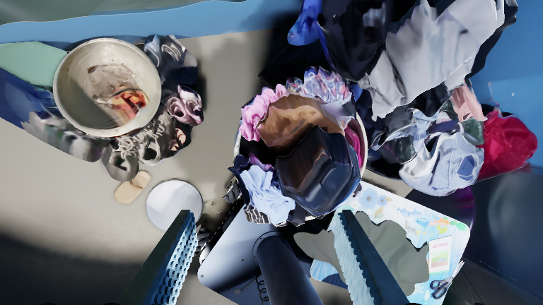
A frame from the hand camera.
Prompt: Is the camera closer to point x=310, y=164 than to the round basin at x=76, y=98?
Response: Yes

Prompt: So how far is the light grey cloth at x=408, y=70 from the red cloth at x=508, y=149 in meters?
Response: About 0.95 m apart.

Prompt: Determine the additional camera distance of the red cloth at x=508, y=149 over the dark blue bag at x=323, y=161. (in meters)
Response: The red cloth at x=508, y=149 sits 0.51 m further back.

Prompt: Looking at this photo, what's the depth of the light grey cloth at x=408, y=70 in meters?
Response: Looks like 0.68 m.

Prompt: Say whether point x=97, y=218 is located less than 3.4 m from the camera that shot this.
Response: Yes

